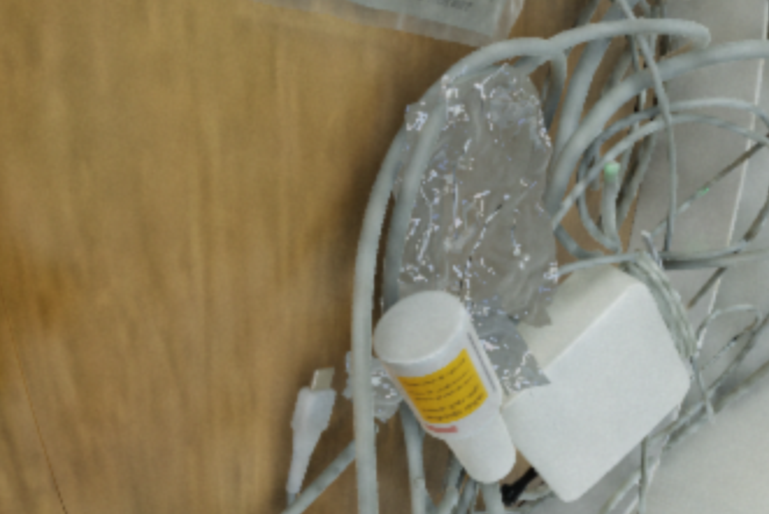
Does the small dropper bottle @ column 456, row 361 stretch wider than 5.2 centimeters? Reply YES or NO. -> NO.
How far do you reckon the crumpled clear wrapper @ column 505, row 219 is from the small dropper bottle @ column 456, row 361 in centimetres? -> 4.3 centimeters.
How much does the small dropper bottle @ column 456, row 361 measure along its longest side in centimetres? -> 4.2 centimeters.
